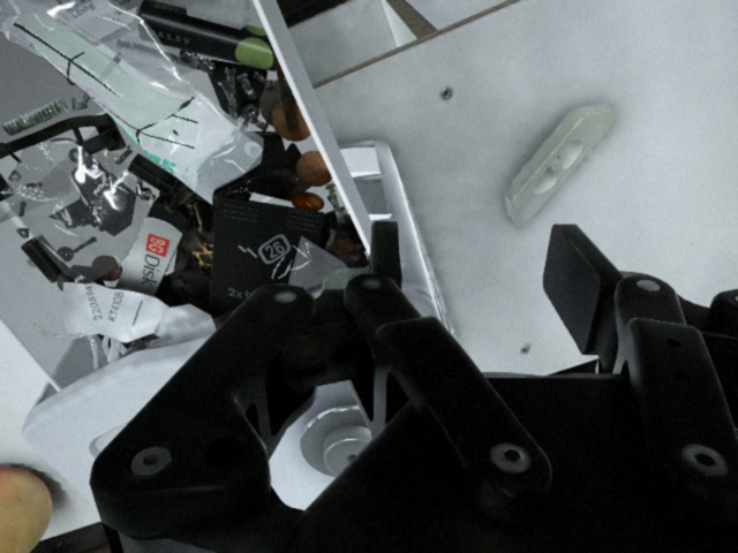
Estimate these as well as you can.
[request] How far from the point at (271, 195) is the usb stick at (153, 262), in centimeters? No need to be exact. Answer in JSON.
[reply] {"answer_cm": 6}
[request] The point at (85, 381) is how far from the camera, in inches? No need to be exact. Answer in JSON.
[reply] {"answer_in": 9}
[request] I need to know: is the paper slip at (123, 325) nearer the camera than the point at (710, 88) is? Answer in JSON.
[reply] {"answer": true}
